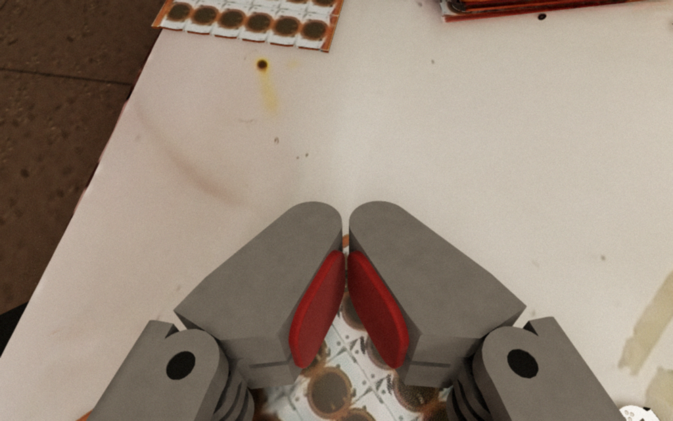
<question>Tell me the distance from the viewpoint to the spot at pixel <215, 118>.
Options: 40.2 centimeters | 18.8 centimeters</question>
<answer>18.8 centimeters</answer>
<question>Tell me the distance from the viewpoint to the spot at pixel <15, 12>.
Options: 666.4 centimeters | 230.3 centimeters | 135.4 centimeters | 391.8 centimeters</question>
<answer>135.4 centimeters</answer>
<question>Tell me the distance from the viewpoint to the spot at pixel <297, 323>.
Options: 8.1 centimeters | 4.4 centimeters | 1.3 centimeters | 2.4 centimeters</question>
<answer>8.1 centimeters</answer>
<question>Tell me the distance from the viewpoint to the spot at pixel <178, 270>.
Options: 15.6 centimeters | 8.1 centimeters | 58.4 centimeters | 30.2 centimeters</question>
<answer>15.6 centimeters</answer>
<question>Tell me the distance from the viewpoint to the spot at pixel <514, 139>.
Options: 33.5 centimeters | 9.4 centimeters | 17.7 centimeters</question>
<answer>17.7 centimeters</answer>
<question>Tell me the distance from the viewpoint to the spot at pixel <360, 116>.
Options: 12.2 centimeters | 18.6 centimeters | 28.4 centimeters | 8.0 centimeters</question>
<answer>18.6 centimeters</answer>
